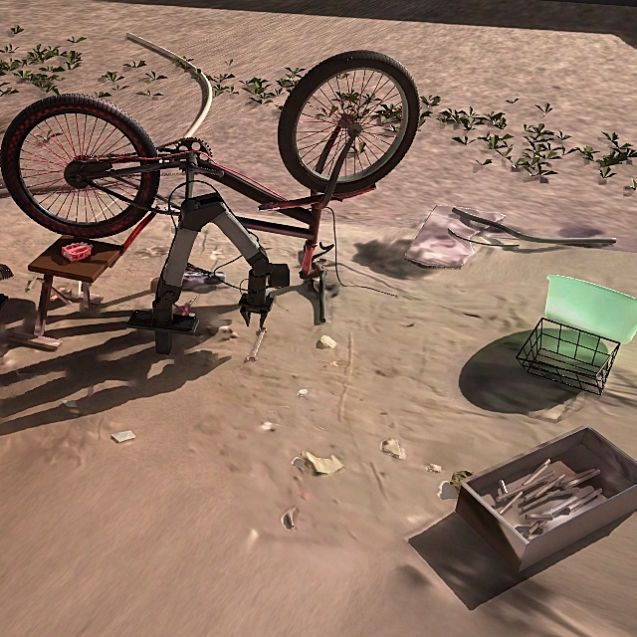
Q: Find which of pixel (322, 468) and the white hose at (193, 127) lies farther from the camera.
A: the white hose at (193, 127)
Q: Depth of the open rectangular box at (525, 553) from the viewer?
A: 192 cm
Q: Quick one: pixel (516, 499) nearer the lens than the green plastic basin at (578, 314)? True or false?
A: true
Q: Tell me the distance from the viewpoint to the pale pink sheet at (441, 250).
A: 331 cm
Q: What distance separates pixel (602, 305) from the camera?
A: 260 cm
